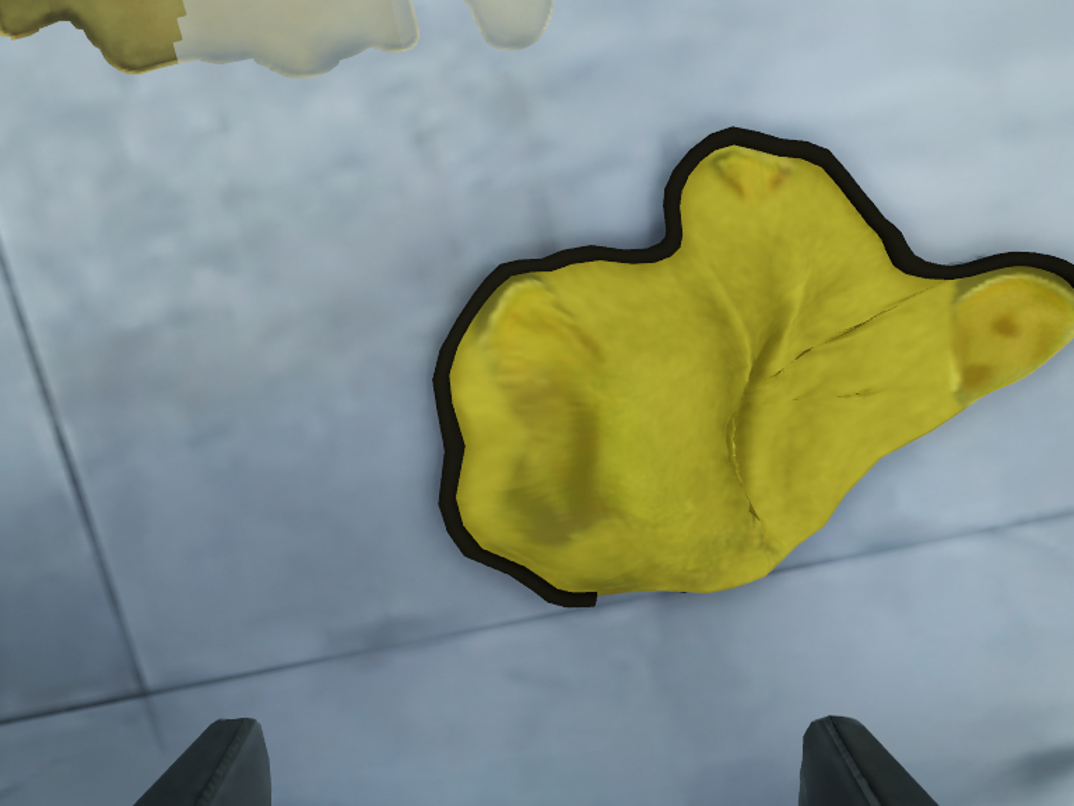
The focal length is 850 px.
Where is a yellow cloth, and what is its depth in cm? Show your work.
Pixel: (652, 382)
Endpoints: (461, 551), (892, 222)
Size in the image = √((892 − 461)² + (551 − 222)²) = 542 px
Actual size ≈ 20.7 cm
Distance = focal length × actual size ÷ size in the image = 850 × 20.7 ÷ 542 = 32.5 cm
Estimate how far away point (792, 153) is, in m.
0.31
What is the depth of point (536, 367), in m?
0.33
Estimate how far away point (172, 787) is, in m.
0.08
